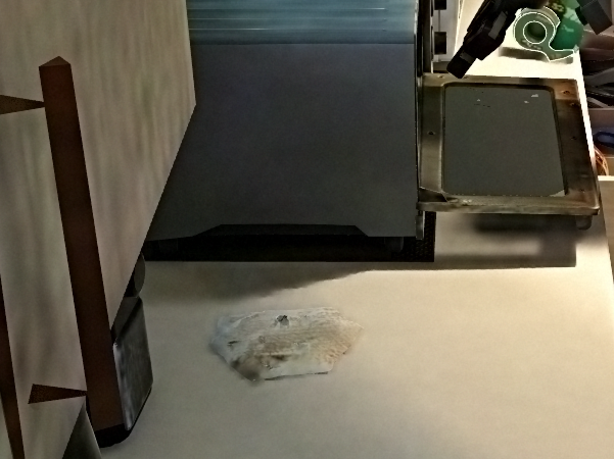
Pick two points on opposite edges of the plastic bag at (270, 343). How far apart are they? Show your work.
Actual size ~ 13.9 cm
Edges: (217, 351), (360, 332)
Size in the image = sqrt((360 - 217)**2 + (351 - 332)**2) = 144 px
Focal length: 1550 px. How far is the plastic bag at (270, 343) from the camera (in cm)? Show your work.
Depth = focal length * actual size / size in the image = 1550 * 13.9 / 144 = 149.6 cm
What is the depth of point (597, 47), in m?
2.557
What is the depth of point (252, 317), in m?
1.533
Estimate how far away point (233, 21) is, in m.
1.562
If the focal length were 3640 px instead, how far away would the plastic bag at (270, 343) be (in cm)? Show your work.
Depth = focal length * actual size / size in the image = 3640 * 13.9 / 144 = 351.4 cm
